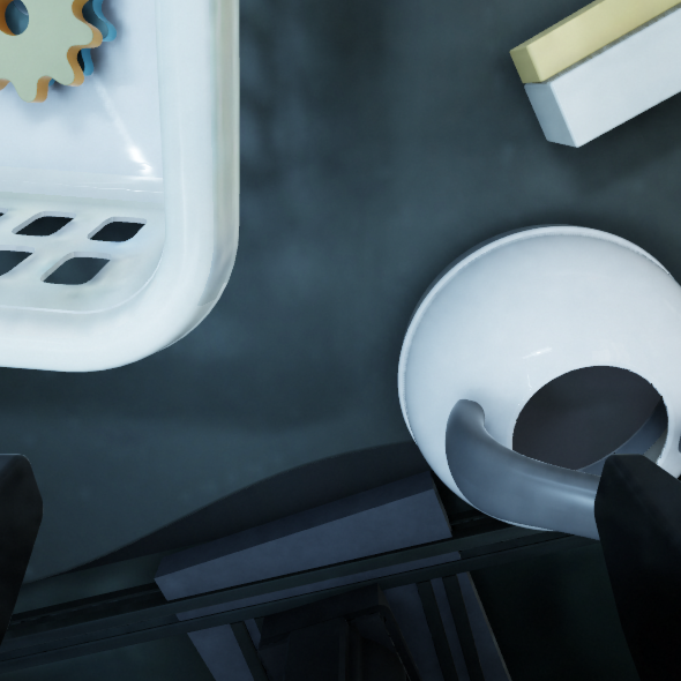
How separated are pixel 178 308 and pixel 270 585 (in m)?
0.192

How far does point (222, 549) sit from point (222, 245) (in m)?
0.196

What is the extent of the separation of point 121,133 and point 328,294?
10.2cm

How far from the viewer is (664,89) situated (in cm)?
21.5

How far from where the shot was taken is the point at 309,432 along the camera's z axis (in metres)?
0.302

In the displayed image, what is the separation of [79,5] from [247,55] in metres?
0.058

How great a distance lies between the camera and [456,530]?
0.305m

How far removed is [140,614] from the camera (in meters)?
0.317

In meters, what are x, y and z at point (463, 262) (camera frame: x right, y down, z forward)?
(0.048, -0.030, 0.258)

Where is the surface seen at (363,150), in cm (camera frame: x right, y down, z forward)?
(0.9, -7.4, 26.0)

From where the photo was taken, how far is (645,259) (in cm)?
24.1

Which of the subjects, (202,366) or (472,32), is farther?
(202,366)

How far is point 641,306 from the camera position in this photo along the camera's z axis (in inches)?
8.64

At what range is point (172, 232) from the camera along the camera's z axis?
15.8 cm

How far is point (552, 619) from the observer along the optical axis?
339 millimetres

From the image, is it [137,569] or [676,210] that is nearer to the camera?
[676,210]

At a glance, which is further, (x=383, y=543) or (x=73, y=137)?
(x=383, y=543)
